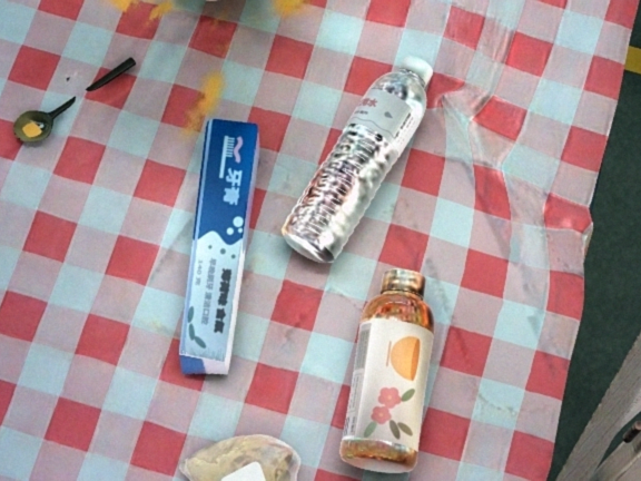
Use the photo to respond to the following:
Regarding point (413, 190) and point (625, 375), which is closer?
point (413, 190)

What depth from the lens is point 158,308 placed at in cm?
128.9

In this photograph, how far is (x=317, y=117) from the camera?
4.443 ft

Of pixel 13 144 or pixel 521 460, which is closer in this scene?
pixel 521 460

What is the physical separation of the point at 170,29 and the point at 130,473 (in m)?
0.430

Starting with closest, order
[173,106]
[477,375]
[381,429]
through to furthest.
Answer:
1. [381,429]
2. [477,375]
3. [173,106]

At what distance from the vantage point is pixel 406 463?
1.191 meters

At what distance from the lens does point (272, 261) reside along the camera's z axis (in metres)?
1.306

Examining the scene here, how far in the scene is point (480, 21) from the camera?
138.0cm

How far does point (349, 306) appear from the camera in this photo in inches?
50.77

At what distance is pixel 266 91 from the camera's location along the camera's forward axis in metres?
1.363

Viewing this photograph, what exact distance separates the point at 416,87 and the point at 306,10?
156mm

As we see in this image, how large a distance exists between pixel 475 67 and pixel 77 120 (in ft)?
1.251

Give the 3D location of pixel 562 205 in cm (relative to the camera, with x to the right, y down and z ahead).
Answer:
(22.3, -3.2, 131.3)

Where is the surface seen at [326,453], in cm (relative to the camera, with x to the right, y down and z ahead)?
(0.5, 18.6, 124.5)

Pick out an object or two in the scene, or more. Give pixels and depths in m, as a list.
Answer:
- water bottle [405, 100]: 1.299 m
- black spoon [30, 129]: 1.346 m
- toothpaste box [233, 160]: 1.288 m
- drink bottle [372, 420]: 1.191 m

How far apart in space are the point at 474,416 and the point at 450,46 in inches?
14.17

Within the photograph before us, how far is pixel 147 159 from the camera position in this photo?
1.341 meters
